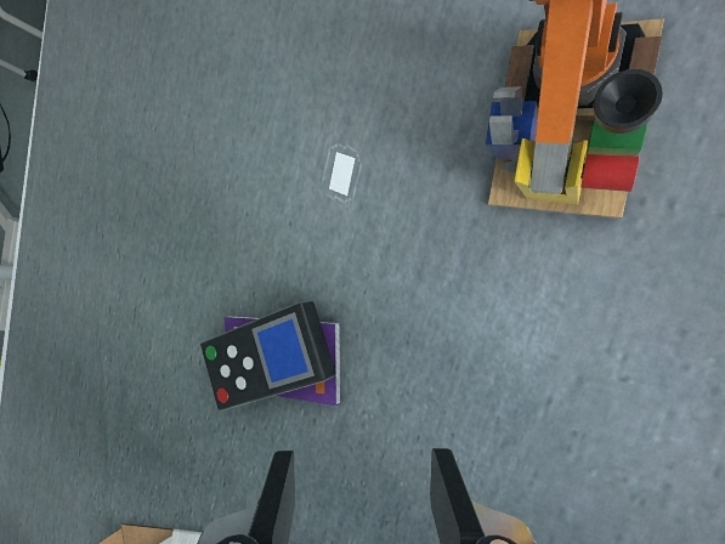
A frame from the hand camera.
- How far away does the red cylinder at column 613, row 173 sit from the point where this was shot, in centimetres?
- It's roughly 18.5 centimetres from the lens.
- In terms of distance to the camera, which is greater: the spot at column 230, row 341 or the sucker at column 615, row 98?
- Probably the spot at column 230, row 341.
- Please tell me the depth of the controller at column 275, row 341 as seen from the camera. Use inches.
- The camera is 12.5 inches from the controller at column 275, row 341.
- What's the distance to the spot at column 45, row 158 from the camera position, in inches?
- It's about 19.8 inches away.
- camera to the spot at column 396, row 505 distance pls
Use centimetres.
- About 30.4 centimetres from the camera.
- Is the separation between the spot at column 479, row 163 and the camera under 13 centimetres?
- No.
